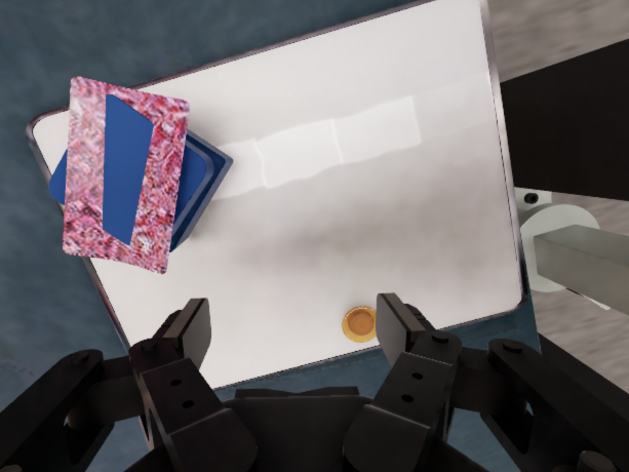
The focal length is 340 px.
**Question:** How much higher or lower than the tool line is the blue block seen at (x=129, y=138), as seen by the wrist camera? Measure in centimetres.
**Answer:** Approximately 7.8 cm up.

**Question:** Fingertips: closer than 20 cm to the pink patterned card seen at (x=85, y=238)? True or false?
**Answer:** true

**Question:** How much does the wrist need to advance for the fingertips to be even with the blue block seen at (x=129, y=138)? Measure in centimetres.
**Answer:** 3.5 cm along the approach axis.

**Question:** Tell me how the hand must move, in its own frame, to be at the spot at (x=480, y=189). Measure in centimetres.
**Answer:** Roughly 13.2 cm right, 4.8 cm up and 9.8 cm forward.

**Question:** What distance lies between the spot at (x=272, y=123) and the tips of the gripper? Measure in centimetres.
**Answer:** Around 13.2 cm, I'd say.

**Question:** Does aligning the hand with the blue block seen at (x=129, y=138) involve moving right? True or false?
**Answer:** false

